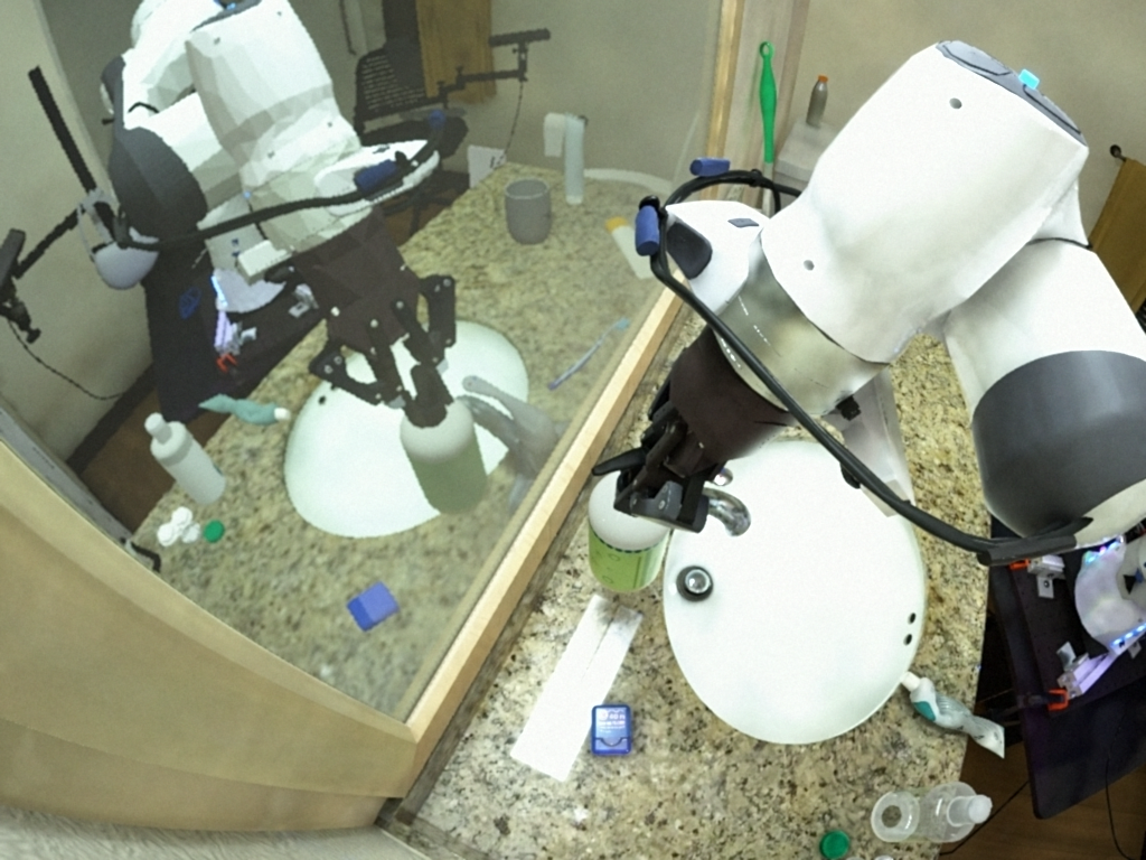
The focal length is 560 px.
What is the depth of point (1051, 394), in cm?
14.7
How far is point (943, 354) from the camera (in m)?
0.845
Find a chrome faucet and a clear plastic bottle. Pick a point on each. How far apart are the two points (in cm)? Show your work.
Chrome faucet: pixel (725, 510), depth ≈ 58.6 cm
Clear plastic bottle: pixel (902, 822), depth ≈ 37.5 cm
Difference in the image plane ≈ 32.1 cm
Depth difference = 58.6 − 37.5 = 21.1 cm
Straight-line distance = √(difference in the image plane² + depth difference²) = √(32.1² + 21.1²) = 38.4 cm
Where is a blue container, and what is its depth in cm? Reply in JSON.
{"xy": [618, 738], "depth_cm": 49.8}
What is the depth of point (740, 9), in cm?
51.9
